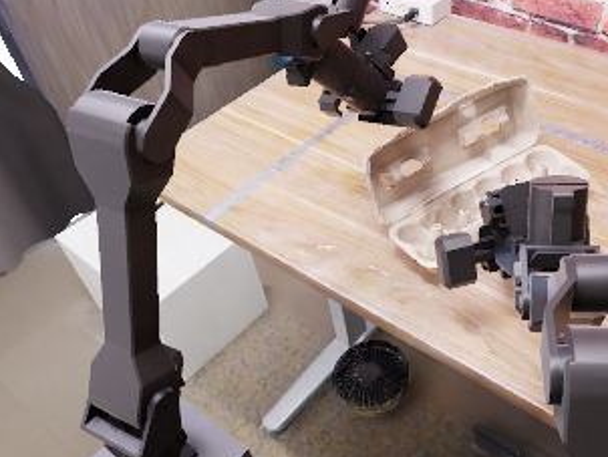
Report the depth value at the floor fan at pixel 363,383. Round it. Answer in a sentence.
The camera sees the floor fan at pixel 363,383 at a depth of 1.7m.
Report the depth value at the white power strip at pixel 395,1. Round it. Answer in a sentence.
The camera sees the white power strip at pixel 395,1 at a depth of 1.4m.
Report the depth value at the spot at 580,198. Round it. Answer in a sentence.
The camera sees the spot at 580,198 at a depth of 0.6m.
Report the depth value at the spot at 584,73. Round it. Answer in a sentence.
The camera sees the spot at 584,73 at a depth of 1.1m.
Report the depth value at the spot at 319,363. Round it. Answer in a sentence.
The camera sees the spot at 319,363 at a depth of 1.8m.
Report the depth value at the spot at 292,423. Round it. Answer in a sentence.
The camera sees the spot at 292,423 at a depth of 1.7m.
